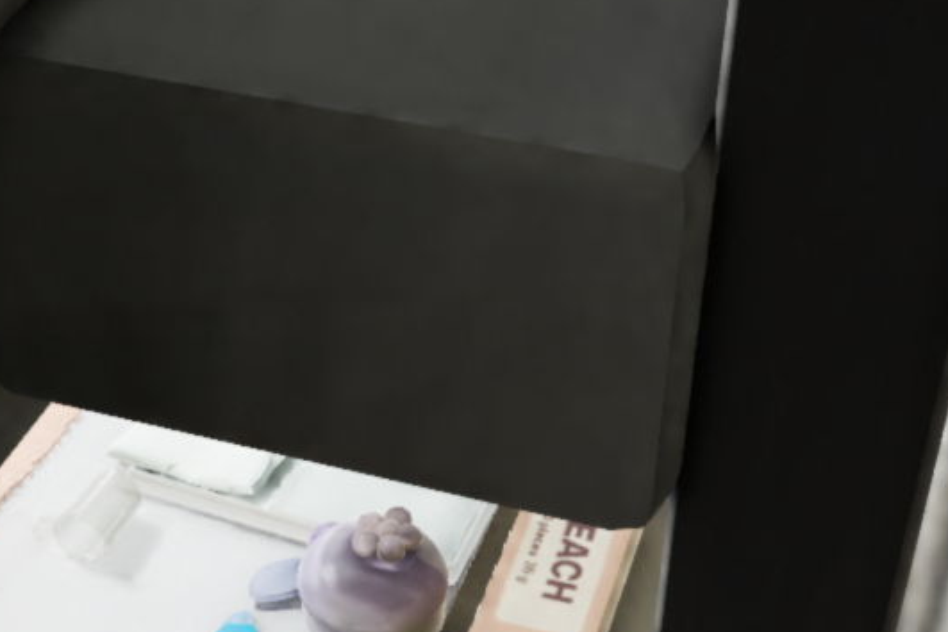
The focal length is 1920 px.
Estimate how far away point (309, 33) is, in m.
0.273
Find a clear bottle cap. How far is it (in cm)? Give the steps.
Position in the image: (99, 507)
Endpoints: (69, 554), (128, 476)
Span in pixels = √((128 - 69)² + (554 - 476)²) = 98 px
Physical span ≈ 3.2 cm
Distance from the camera = focal length × physical span / span in pixels = 1920 × 3.2 / 98 = 62.7 cm
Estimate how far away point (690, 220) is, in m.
0.253
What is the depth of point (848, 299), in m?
0.260
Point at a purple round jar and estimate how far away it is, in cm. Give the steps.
Position in the image: (343, 590)
Endpoints: (310, 631), (431, 539)
Span in pixels = √((431 - 310)² + (631 - 539)²) = 152 px
Physical span ≈ 4.6 cm
Distance from the camera = focal length × physical span / span in pixels = 1920 × 4.6 / 152 = 58.1 cm
